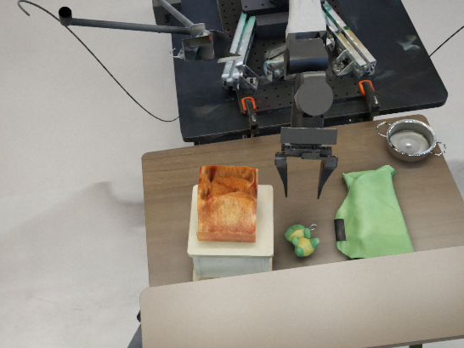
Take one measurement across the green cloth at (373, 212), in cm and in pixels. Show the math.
Actual size: about 12.9 cm
Endpoints: (334, 220), (400, 208)
Size in pixels = sqrt((400 - 334)^2 + (220 - 208)^2) = 67 px
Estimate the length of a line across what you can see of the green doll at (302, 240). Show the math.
Actual size: about 6.1 cm
Endpoints: (299, 224), (305, 256)
Size in pixels = sqrt((305 - 299)^2 + (256 - 224)^2) = 33 px
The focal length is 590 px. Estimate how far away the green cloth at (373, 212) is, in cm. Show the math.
Depth = focal length * actual size / size in pixels = 590 * 12.9 / 67 = 113.6 cm
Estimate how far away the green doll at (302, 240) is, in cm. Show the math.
Depth = focal length * actual size / size in pixels = 590 * 6.1 / 33 = 109.1 cm
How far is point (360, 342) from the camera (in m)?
0.879
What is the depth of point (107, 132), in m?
2.315
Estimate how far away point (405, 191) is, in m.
1.174
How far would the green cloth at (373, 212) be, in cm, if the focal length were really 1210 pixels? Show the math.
Depth = focal length * actual size / size in pixels = 1210 * 12.9 / 67 = 233.0 cm
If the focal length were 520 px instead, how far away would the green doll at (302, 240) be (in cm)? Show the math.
Depth = focal length * actual size / size in pixels = 520 * 6.1 / 33 = 96.1 cm
